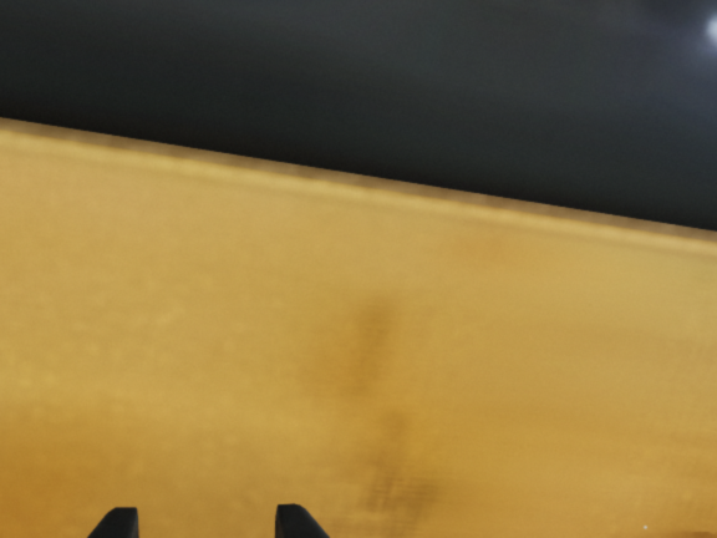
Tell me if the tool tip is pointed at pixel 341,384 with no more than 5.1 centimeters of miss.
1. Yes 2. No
1
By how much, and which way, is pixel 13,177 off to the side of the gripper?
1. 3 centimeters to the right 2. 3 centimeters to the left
2
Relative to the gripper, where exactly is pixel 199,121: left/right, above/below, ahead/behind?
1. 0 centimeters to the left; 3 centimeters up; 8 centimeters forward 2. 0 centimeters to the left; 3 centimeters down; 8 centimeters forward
1
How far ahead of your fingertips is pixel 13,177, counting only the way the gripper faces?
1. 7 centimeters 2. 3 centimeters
1
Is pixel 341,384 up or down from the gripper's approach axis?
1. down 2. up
1
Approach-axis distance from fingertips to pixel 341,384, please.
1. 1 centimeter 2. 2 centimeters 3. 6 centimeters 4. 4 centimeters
3
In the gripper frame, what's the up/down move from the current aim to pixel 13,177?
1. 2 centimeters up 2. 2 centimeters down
1
